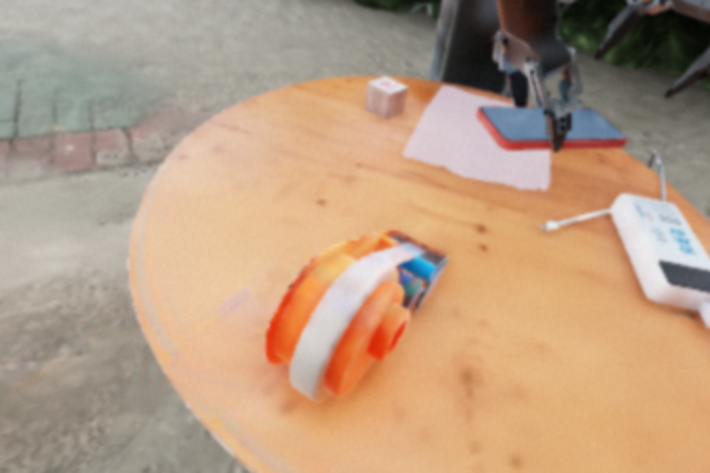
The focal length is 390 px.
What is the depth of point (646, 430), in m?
0.287
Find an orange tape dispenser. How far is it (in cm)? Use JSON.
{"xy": [331, 294], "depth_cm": 21.9}
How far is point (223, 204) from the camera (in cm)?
39.7
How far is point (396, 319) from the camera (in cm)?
24.6
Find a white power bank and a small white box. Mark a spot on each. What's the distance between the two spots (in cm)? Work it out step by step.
White power bank: at (662, 258), depth ≈ 38.8 cm
Small white box: at (382, 92), depth ≈ 55.9 cm
Gap across the image ≈ 36.2 cm
Depth gap = 55.9 - 38.8 = 17.1 cm
Straight-line distance = sqrt(gap across the image^2 + depth gap^2) = sqrt(36.2^2 + 17.1^2) = 40.0 cm
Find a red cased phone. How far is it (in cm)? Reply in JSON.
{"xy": [513, 133], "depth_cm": 41.2}
